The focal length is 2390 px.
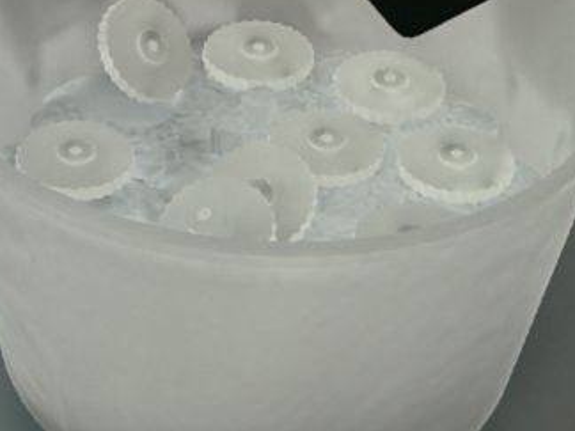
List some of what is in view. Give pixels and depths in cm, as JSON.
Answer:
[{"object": "small white plastic gear", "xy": [252, 62], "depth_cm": 34.1}]

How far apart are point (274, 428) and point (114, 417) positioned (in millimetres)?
21

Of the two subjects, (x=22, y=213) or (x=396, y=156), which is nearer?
(x=22, y=213)

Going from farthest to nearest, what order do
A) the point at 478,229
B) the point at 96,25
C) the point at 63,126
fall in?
the point at 96,25
the point at 63,126
the point at 478,229

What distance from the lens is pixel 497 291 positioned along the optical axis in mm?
297

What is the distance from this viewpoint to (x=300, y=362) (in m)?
0.291

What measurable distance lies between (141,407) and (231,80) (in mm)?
58

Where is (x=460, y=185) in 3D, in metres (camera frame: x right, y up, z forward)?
(0.023, 0.004, 0.320)

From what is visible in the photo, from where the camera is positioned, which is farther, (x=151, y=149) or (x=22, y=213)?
(x=151, y=149)

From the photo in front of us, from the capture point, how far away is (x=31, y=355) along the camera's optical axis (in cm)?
31.1

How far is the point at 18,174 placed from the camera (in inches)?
11.18

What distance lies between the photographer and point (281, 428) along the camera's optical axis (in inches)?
11.82

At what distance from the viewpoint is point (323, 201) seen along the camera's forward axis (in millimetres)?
326

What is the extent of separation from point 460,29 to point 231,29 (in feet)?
0.109

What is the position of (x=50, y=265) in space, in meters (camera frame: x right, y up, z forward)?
(-0.029, -0.006, 0.290)

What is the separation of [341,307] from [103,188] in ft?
0.156

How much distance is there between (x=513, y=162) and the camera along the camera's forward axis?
0.326 m

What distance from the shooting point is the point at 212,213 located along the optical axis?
0.306 m
